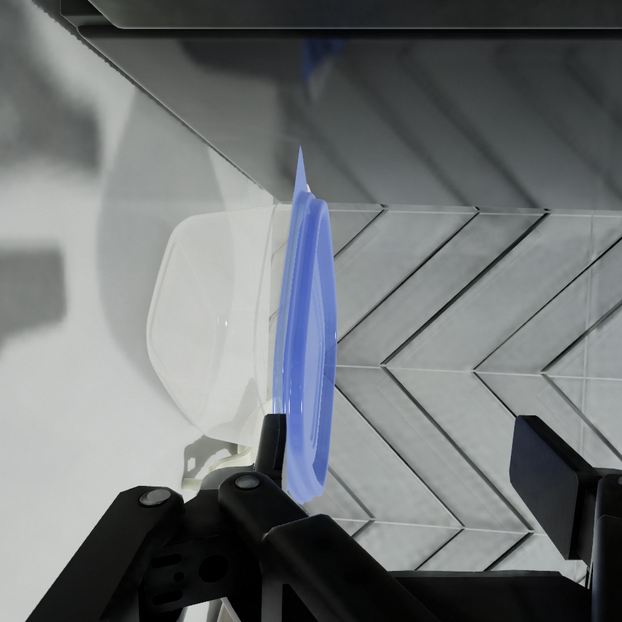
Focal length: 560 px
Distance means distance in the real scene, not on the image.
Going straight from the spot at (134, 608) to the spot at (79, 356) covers 0.12 metres.
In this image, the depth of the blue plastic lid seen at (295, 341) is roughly 0.19 metres.
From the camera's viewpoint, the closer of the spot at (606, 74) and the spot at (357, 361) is the spot at (606, 74).
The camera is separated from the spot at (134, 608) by 0.09 metres.
